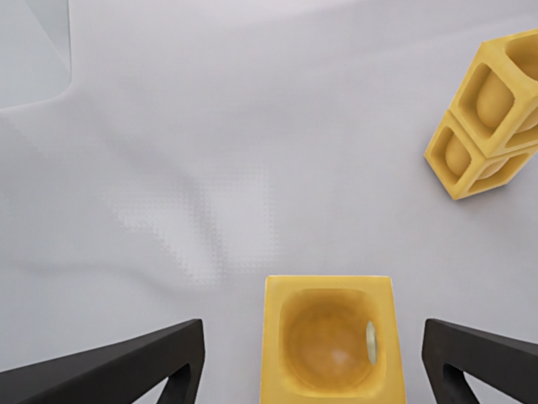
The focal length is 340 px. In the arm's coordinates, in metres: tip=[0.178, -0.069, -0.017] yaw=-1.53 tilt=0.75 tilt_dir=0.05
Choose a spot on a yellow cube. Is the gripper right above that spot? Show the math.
Yellow cube: pixel (520, 89)
Spot straight below the gripper: (311, 345)
Gap right in the picture ≈ 0.103 m
Gap up in the picture ≈ 0.115 m
Picture right, in the arm's axes = (cos(yaw), sin(yaw)) = (cos(-1.53), sin(-1.53)) = (0.041, -0.999)
Picture up, in the arm's axes = (-sin(yaw), cos(yaw)) = (0.999, 0.041)
Move = gap right * picture right + gap up * picture up = 0.103 * (0.041, -0.999) + 0.115 * (0.999, 0.041) = (0.119, -0.098) m
Target = tip + move = (0.178, -0.069) + (0.119, -0.098) = (0.297, -0.167) m
Length of the move = sqrt(0.119^2 + (-0.098)^2) = 0.154 m
Lined up (within 0.02 m)? 0.154 >= 0.02, so no
